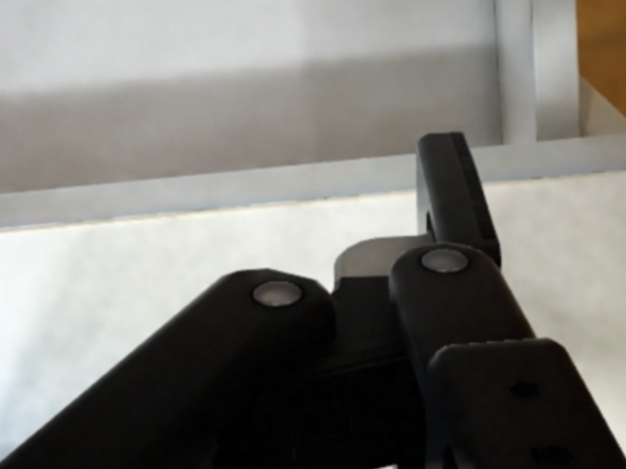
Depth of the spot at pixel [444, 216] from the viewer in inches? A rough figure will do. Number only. 5
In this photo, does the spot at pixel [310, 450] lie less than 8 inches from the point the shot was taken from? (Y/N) Y
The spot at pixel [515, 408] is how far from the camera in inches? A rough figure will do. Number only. 4
